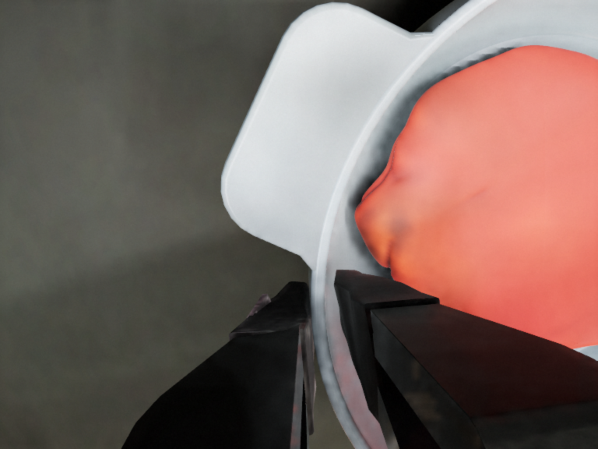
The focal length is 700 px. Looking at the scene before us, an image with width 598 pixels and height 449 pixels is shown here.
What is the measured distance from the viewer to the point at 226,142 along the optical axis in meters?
0.18

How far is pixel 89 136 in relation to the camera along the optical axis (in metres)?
0.18

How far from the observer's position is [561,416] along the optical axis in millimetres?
72

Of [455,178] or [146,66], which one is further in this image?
[146,66]

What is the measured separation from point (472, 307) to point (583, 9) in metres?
0.07

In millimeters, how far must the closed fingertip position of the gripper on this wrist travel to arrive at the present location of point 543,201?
56

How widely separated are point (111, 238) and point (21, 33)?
0.182 ft

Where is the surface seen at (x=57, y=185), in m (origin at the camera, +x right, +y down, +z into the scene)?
(-0.062, -0.010, 0.180)

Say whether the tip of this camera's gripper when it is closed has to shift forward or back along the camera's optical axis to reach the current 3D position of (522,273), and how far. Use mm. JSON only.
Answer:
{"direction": "forward", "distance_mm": 19}

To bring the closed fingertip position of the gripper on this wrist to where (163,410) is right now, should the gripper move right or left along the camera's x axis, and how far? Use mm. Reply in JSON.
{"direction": "left", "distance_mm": 21}

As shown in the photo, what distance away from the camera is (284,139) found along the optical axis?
0.11 meters

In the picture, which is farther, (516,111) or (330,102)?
(516,111)

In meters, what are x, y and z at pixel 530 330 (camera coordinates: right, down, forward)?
(0.056, 0.026, 0.170)

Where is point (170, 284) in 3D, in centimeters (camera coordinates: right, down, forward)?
(-3.5, 1.6, 19.2)

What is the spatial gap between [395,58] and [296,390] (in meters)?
0.05

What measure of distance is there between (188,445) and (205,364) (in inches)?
1.00

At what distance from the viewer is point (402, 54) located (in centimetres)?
11.0

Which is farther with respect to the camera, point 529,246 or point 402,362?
point 529,246

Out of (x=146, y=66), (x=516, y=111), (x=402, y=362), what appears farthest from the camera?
(x=146, y=66)

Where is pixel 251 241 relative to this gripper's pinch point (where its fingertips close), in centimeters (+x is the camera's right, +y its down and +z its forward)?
(-1.7, -0.9, 4.5)

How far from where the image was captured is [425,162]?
152 millimetres

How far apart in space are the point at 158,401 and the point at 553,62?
114mm

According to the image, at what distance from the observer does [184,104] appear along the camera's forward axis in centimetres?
17.8

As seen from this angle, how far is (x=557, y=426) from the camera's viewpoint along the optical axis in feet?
0.23

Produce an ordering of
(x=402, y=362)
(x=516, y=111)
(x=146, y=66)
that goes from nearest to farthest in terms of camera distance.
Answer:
(x=402, y=362)
(x=516, y=111)
(x=146, y=66)

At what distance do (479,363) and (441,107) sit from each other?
3.03 inches

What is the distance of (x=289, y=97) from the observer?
0.11 metres
